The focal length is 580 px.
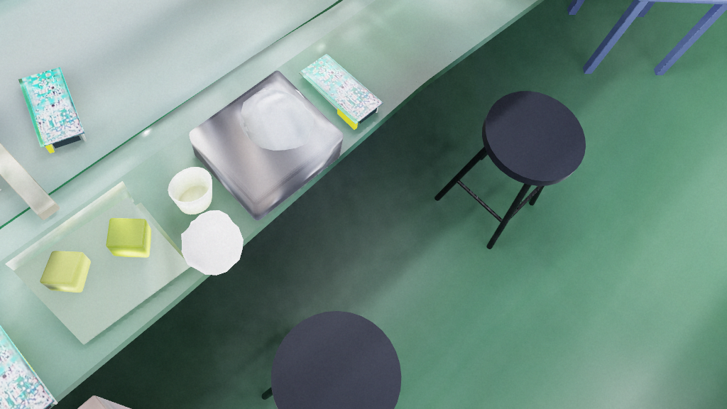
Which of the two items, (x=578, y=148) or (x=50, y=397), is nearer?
(x=50, y=397)

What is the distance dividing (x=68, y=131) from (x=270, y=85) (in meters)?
0.36

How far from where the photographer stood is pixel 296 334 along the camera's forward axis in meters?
1.31

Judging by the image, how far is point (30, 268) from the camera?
0.89 meters

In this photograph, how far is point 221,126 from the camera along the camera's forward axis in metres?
1.00

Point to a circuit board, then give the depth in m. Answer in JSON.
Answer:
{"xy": [43, 94], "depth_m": 1.055}

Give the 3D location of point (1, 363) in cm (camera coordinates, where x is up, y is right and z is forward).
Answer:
(-23.5, -53.8, 86.3)

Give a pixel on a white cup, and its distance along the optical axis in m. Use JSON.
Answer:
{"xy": [188, 185], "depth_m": 1.026}

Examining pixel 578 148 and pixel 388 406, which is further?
pixel 578 148

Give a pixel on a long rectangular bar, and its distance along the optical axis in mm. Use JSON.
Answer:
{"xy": [28, 192], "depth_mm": 968}

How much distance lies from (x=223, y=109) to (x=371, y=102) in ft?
0.93

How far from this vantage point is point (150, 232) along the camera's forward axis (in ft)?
3.12

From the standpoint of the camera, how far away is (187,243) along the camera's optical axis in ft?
3.06

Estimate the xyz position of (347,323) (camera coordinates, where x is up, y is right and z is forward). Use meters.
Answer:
(-0.274, -0.037, 1.340)

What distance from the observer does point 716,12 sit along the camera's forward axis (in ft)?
6.68

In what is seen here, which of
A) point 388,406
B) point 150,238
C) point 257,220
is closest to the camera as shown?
point 150,238

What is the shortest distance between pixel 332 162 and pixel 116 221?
387 millimetres

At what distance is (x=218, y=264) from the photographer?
36.73 inches

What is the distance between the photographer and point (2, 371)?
2.815 ft

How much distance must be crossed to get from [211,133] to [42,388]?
1.535 feet
